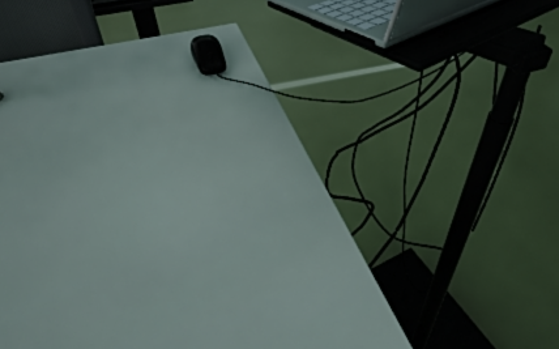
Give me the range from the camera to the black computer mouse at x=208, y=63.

~0.764 metres.

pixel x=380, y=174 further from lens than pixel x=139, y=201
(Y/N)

Y.

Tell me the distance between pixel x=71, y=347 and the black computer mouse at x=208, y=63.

~0.475 metres.

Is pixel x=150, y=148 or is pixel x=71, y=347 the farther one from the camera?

Pixel x=150, y=148.

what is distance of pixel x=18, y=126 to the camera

~0.700 metres.

